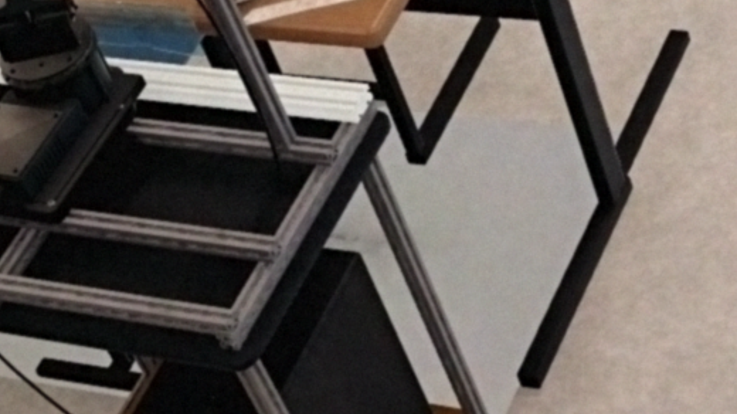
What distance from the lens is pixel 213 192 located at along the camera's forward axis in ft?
7.501

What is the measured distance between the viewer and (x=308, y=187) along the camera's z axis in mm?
2218

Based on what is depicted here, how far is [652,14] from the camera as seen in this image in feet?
10.666

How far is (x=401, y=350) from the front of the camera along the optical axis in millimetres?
2500

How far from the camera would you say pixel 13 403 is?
3091mm

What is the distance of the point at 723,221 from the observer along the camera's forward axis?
2920 millimetres

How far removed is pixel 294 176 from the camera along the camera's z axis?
7.433 feet

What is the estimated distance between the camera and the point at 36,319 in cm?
223.3

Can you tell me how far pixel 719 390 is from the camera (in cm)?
272.3
